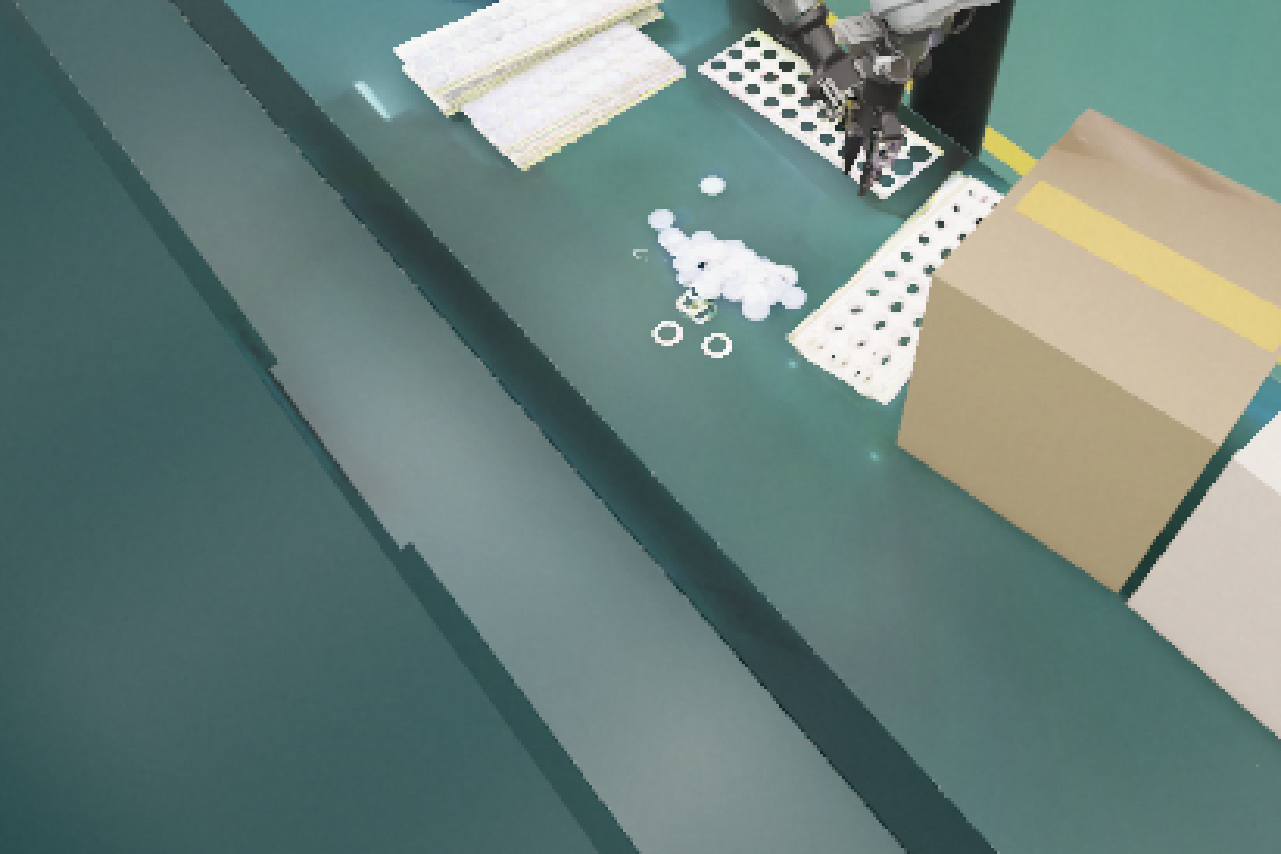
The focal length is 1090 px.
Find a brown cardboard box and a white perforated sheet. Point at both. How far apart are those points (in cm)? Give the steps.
Brown cardboard box: pixel (1051, 400), depth ≈ 97.4 cm
White perforated sheet: pixel (811, 328), depth ≈ 129.5 cm
Offset in the image plane ≈ 21.0 cm
Depth offset = 129.5 - 97.4 = 32.1 cm
Straight-line distance = √(offset in the image plane² + depth offset²) = √(21.0² + 32.1²) = 38.4 cm
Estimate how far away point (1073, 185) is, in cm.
102.8
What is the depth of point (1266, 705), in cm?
101.9
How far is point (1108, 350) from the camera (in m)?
0.920
